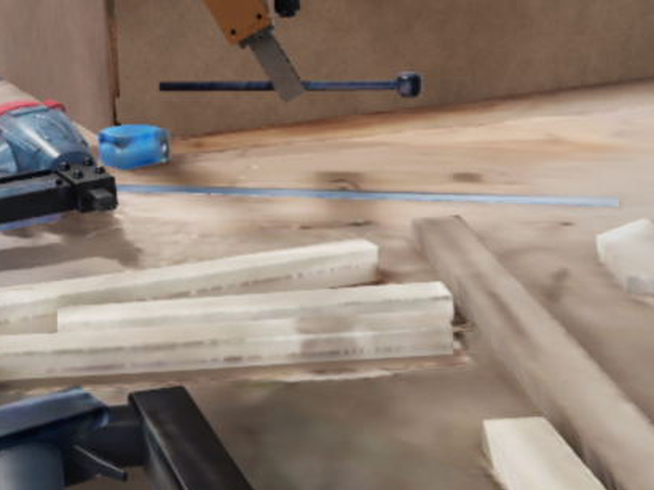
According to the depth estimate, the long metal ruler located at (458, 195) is 1.27 m from the camera.
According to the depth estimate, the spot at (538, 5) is 1.72 m from the camera.
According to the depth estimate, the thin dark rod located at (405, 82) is 1.33 m from the camera.
